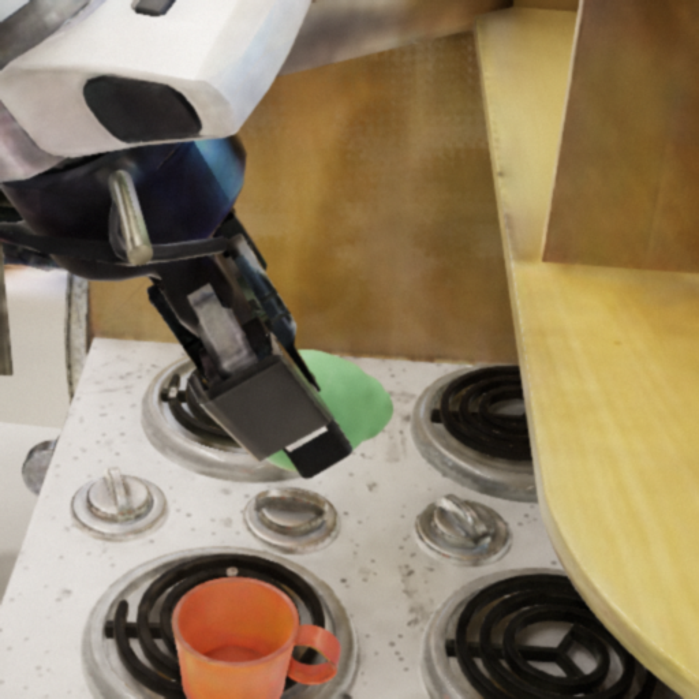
Distance of the stove knob @ (120,493) from the lens in millimetres? Just the number. Answer: 770
Give the 3D distance separating the stove knob @ (120,493) and the point at (103,48). [millimetres] Just the number. Answer: 424
Depth difference? the point at (19,331) vs. the orange-red cup @ (231,660). [millimetres] Just the number. Answer: 1331
Is the point at (339,90) more remote from the camera than the point at (103,48)? Answer: Yes
What's the 3D distance the orange-red cup @ (231,660) to the point at (148,399) in millimetres? Just the number. Answer: 237
Find the distance between the point at (141,92) and the point at (277,571). [millimetres] Just the number. Answer: 393
Please tell me the depth of the point at (291,679) as seen from the camera. [millimetres] Just the number. Answer: 663
please estimate depth for the point at (277,571)
[millimetres] Just the number. Answer: 726
